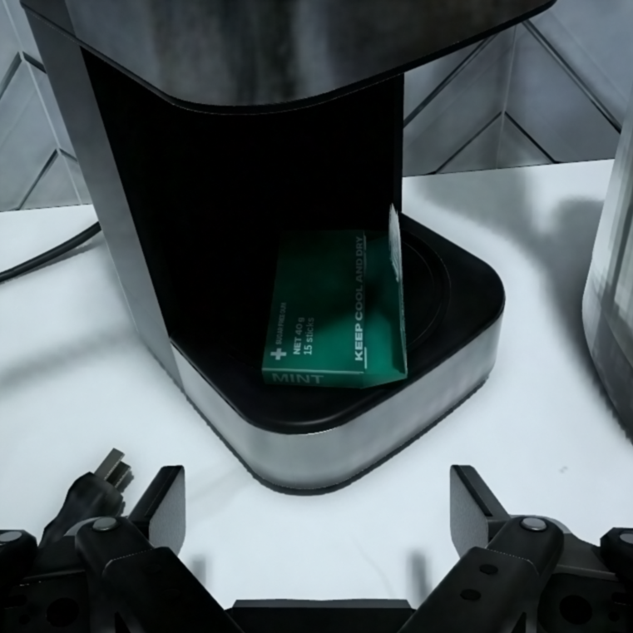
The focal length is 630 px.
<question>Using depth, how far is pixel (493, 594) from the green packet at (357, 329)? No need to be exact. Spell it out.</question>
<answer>sixteen centimetres</answer>
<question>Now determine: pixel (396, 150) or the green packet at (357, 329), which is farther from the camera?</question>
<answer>pixel (396, 150)</answer>
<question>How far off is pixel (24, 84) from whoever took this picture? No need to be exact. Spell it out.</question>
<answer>thirty-nine centimetres</answer>
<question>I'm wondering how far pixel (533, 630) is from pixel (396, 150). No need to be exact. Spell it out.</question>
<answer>twenty-four centimetres</answer>
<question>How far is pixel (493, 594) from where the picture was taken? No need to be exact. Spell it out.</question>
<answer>ten centimetres</answer>
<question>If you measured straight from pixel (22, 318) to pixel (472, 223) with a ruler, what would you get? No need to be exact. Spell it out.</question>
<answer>twenty-eight centimetres</answer>
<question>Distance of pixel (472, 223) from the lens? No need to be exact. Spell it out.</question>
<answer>forty centimetres</answer>
